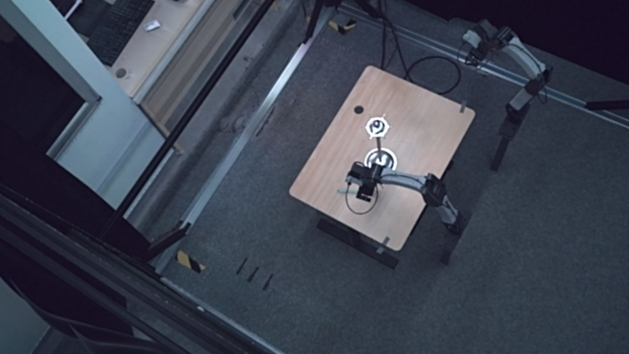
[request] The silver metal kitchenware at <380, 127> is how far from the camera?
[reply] The image puts the silver metal kitchenware at <380, 127> at a depth of 2.52 meters.
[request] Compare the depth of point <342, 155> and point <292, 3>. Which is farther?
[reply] Depth comparison of point <342, 155> and point <292, 3>: the farther is point <292, 3>.
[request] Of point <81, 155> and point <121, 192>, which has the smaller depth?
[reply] Between point <81, 155> and point <121, 192>, the one closer to the camera is point <81, 155>.
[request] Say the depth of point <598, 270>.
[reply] Along the camera's viewing axis, point <598, 270> is 3.18 meters out.
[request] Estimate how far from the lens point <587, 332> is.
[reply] From where the picture was taken, point <587, 332> is about 3.08 meters away.
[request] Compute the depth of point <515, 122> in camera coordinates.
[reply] Looking through the camera, point <515, 122> is about 2.85 meters away.
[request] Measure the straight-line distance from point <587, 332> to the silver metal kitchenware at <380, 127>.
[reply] A straight line from point <587, 332> to the silver metal kitchenware at <380, 127> would be 1.59 meters long.
